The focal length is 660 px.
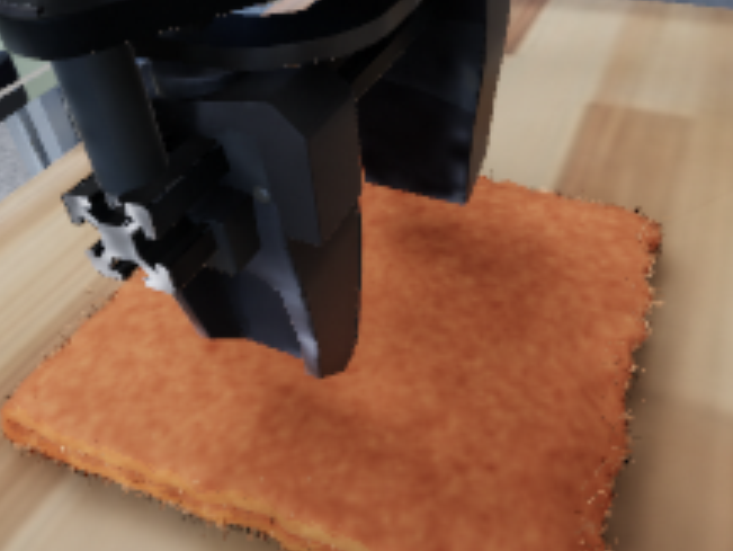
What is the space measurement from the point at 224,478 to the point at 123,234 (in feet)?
0.179

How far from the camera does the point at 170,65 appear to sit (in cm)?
6.4

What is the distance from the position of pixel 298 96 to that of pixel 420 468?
63 mm

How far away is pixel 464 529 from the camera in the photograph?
9.5cm

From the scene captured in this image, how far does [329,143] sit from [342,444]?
0.058 m

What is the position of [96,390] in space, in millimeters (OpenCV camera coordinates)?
(-47, 20, 116)

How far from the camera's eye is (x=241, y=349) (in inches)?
4.76

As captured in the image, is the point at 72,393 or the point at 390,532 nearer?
the point at 390,532

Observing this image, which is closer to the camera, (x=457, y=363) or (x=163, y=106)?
(x=163, y=106)

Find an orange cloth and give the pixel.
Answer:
(376, 464)

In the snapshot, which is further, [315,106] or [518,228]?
[518,228]

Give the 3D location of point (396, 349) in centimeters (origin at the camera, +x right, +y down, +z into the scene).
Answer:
(0.5, 1.3, 11.9)

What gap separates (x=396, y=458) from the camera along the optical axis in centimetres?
10.3

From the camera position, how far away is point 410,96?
0.400 feet

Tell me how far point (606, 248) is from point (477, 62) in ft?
0.162

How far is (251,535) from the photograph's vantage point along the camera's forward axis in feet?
0.347

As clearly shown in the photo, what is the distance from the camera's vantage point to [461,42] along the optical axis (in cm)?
11.1

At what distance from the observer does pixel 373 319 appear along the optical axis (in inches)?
4.90
